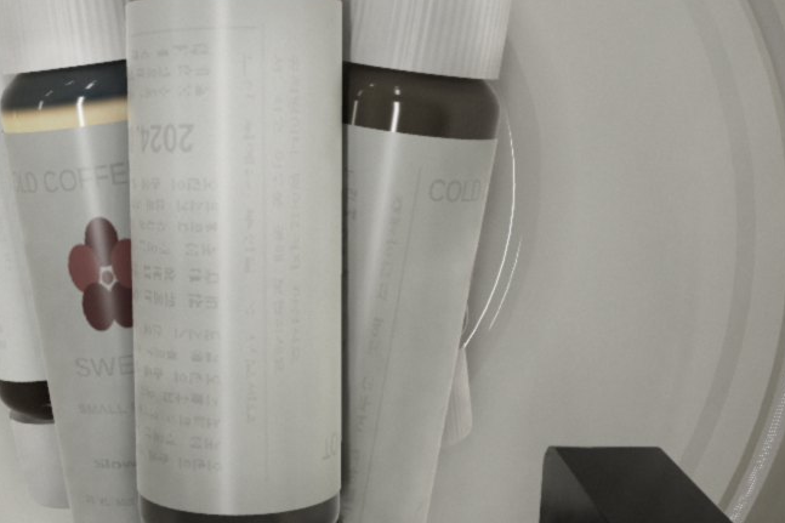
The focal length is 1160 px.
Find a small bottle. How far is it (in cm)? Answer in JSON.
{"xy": [237, 46], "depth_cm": 11.8}
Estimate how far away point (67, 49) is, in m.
0.133
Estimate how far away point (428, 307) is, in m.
0.138
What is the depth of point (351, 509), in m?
0.143
